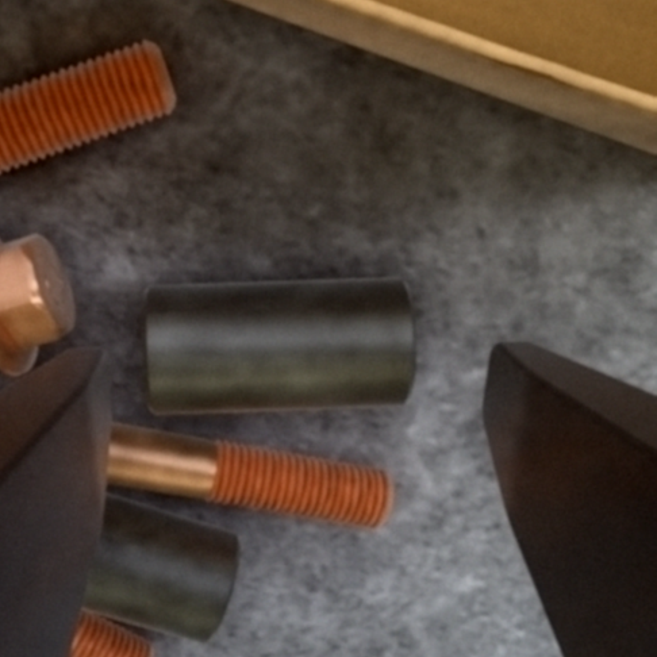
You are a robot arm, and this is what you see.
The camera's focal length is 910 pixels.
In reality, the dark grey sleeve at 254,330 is 1.8 centimeters wide.
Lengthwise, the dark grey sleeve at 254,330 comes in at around 3.6 centimeters.
